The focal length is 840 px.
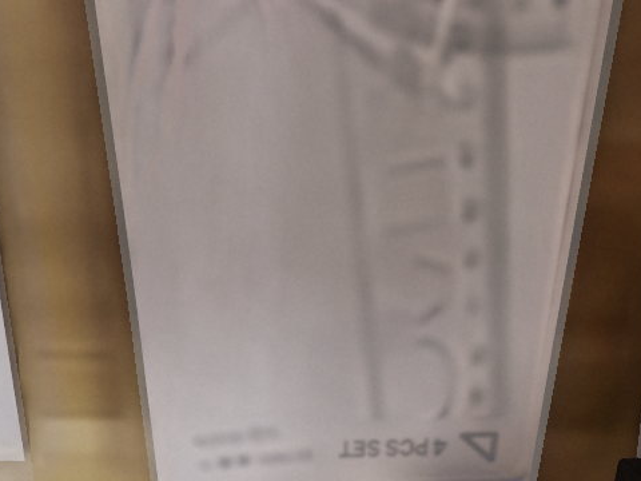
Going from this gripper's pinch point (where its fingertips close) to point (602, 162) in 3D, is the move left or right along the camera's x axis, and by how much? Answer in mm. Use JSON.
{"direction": "right", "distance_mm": 53}

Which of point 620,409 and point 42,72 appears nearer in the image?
point 42,72

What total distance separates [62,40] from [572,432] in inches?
4.86

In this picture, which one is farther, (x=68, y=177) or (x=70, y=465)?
(x=70, y=465)

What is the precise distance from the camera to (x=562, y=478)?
0.178 meters

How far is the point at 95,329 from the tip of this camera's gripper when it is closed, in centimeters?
6.1

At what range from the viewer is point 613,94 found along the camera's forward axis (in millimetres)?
140

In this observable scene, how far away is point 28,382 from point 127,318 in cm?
2.6

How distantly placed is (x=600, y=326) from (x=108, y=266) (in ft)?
0.305

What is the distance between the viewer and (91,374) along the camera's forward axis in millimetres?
164

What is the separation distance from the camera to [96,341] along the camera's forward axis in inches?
6.30

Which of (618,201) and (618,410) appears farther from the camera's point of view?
(618,410)

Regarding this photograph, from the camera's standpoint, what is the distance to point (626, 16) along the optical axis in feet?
0.441

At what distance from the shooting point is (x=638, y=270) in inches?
6.13

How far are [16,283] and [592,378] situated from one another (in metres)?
0.112

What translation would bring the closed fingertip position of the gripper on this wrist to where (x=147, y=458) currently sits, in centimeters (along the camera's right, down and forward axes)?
(-3.1, 1.0, 6.0)

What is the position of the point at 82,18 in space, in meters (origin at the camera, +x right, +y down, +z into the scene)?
(-0.038, -0.035, 0.132)

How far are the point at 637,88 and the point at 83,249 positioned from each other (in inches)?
3.91

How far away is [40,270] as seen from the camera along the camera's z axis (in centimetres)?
15.3

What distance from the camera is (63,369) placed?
163 millimetres

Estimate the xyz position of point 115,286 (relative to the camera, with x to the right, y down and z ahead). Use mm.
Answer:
(-38, 9, 155)

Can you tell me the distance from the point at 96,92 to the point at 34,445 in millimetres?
78

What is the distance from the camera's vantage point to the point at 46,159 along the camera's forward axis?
0.143m

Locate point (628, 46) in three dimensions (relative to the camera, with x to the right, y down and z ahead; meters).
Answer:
(0.049, -0.031, 0.137)
